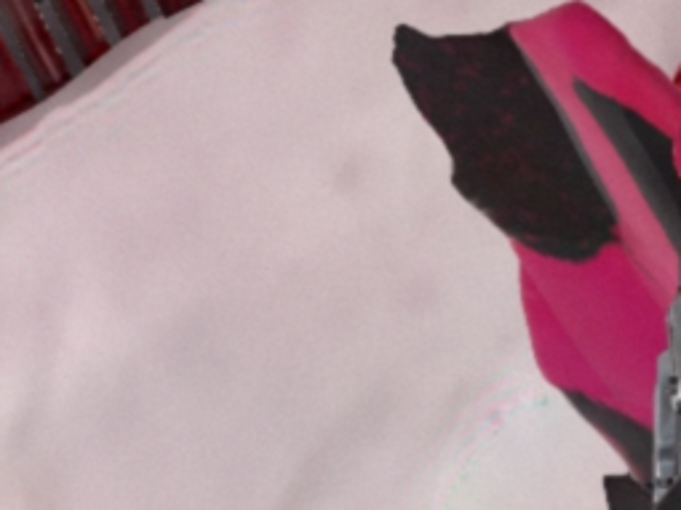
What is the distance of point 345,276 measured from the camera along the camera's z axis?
4.985 feet

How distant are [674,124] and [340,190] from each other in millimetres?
980

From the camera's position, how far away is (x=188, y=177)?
1627 mm

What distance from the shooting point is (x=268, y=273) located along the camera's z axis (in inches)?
60.88

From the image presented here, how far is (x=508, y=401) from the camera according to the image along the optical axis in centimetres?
140.7

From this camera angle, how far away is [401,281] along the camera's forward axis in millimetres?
1497

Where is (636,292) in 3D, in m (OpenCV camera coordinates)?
(0.137, 0.018, 0.785)

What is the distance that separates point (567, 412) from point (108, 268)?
0.463 metres

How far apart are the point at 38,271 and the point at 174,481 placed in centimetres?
27.3

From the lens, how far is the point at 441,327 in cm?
146.1

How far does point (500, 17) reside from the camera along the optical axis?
1.621 m

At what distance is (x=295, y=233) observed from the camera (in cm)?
156.0

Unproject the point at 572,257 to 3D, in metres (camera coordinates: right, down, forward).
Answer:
(0.111, 0.001, 0.812)

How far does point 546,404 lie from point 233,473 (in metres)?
0.269

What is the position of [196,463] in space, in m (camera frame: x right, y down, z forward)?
(-0.120, 0.175, 1.468)

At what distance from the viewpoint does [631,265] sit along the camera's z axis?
2.532 feet

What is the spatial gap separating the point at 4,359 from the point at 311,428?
0.306m
